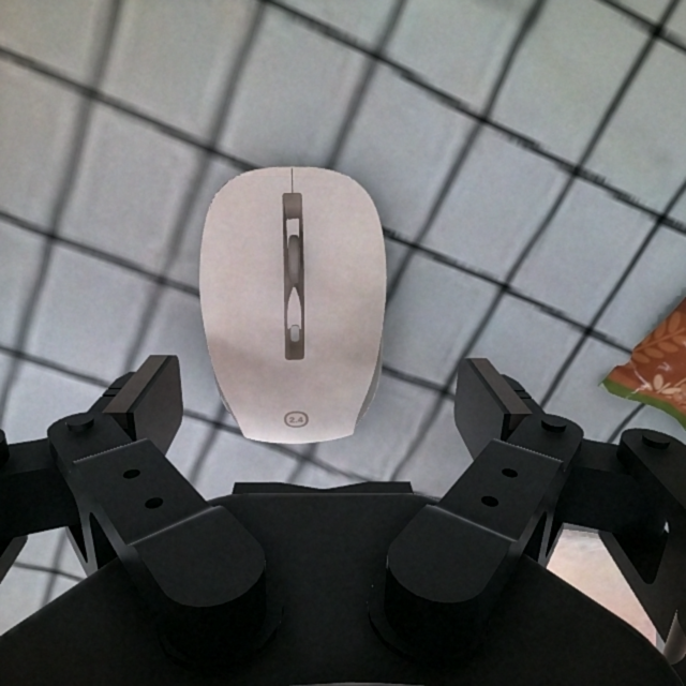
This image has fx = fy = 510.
The point at (273, 170) has a depth from the camera of 158 mm.
The camera depth at the point at (179, 518) is 70 mm.
The white mouse near (259, 321) and the point at (273, 170) are 47 mm apart.
Measured from the camera, the white mouse near (259, 321) is 157 mm away.
The point at (505, 453) is at a depth of 88 mm.
The camera is separated from the point at (434, 521) by 67 mm.
Measured from the camera, the point at (369, 490) is 89 mm away.
Of the point at (212, 292) and the point at (609, 498), the more remote from the camera is the point at (212, 292).
